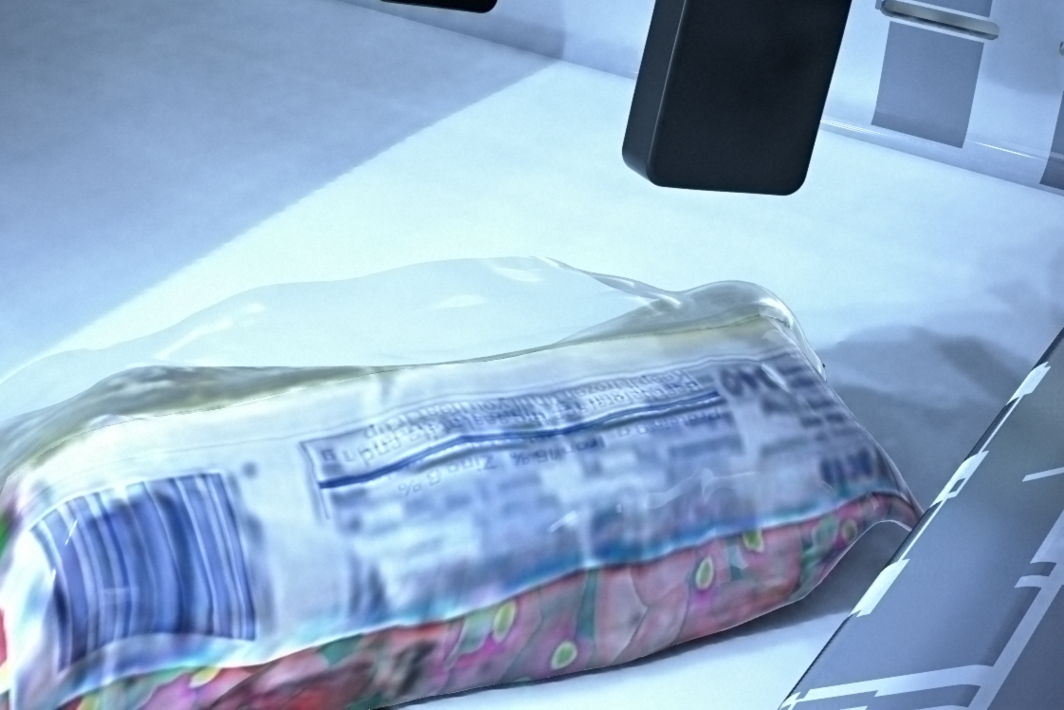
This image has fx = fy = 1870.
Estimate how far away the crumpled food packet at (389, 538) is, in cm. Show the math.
True size ≈ 6.5 cm
Opposite edges: (352, 278), (413, 699)
Size in pixels = sqrt((413 - 352)^2 + (699 - 278)^2) = 425 px
Depth = focal length * true size / size in pixels = 1870 * 6.5 / 425 = 28.6 cm
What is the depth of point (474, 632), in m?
0.28
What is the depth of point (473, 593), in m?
0.28
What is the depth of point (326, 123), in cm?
46.1
